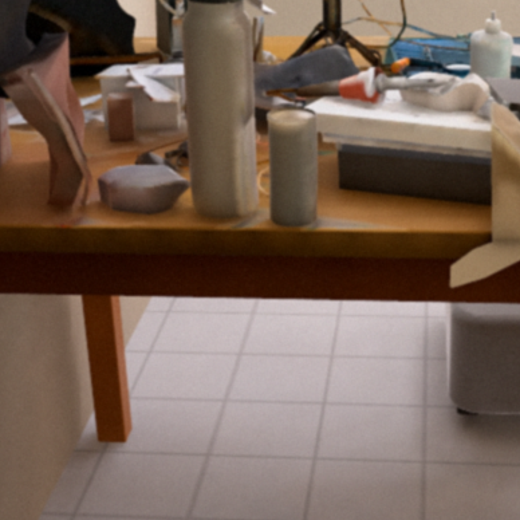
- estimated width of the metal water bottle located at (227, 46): 0.2 ft
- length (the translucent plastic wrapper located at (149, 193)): 0.3 ft
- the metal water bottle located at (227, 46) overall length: 0.7 ft
